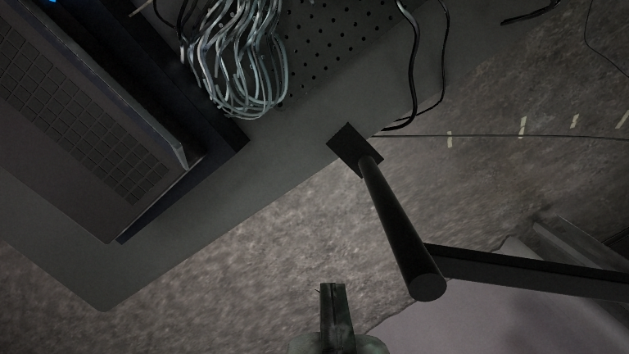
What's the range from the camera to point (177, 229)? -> about 58.3 centimetres
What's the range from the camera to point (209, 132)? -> about 40.8 centimetres
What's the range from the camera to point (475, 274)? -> about 25.1 centimetres
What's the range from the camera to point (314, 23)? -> about 41.9 centimetres
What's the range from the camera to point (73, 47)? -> about 15.0 centimetres
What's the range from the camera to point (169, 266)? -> about 62.1 centimetres
